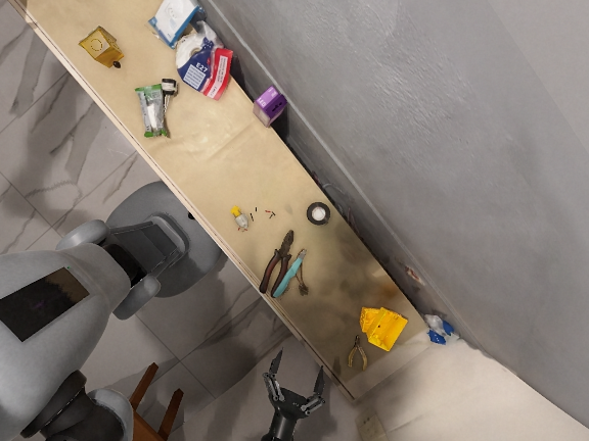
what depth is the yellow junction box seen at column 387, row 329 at I'd estimate 35.9 in.
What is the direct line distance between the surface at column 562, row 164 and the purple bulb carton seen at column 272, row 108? Estimated: 22.4 in.
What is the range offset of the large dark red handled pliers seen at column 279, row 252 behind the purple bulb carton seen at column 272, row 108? Around 6.3 in deeper.
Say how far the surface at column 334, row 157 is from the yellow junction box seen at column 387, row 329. About 20.9 in apart.
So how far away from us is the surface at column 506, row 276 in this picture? About 18.8 in from the camera.
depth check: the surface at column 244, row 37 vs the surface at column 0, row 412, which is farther I think the surface at column 244, row 37.
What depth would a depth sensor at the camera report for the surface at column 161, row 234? Estimated at 49.0 in.
